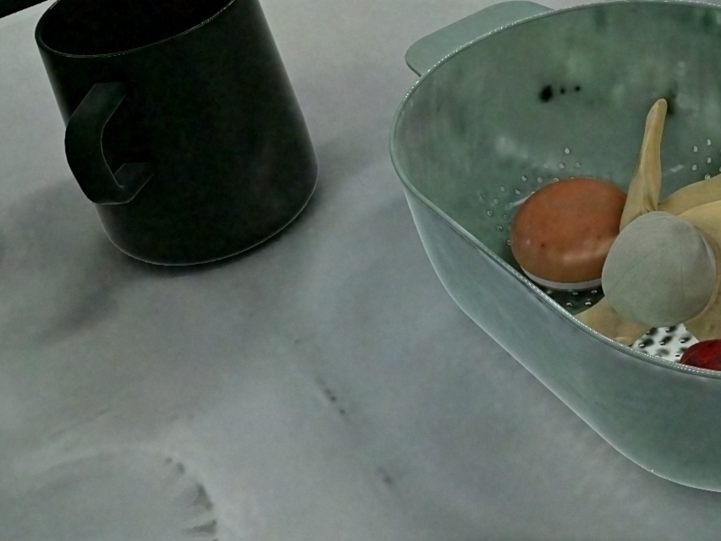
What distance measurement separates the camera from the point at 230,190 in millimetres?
554

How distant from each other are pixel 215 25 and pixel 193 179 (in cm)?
7.6

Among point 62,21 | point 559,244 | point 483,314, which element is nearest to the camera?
point 483,314

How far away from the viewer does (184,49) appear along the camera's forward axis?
0.514 metres

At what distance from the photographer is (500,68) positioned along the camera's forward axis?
0.515 metres

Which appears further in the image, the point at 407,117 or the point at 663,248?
the point at 407,117

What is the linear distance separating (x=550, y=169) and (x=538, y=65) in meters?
0.052

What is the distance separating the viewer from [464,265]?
1.363 feet

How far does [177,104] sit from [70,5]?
106 mm

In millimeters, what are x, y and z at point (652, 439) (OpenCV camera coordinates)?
(96, 55, 358)

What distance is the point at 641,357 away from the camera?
33.0cm

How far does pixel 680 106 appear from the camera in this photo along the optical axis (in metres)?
0.518

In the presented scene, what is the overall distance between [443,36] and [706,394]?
246 mm

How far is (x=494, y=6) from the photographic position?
52.6cm

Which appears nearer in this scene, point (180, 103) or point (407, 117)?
point (407, 117)

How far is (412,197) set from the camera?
428 mm

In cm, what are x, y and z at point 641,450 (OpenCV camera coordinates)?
(9.5, 6.0, 36.9)
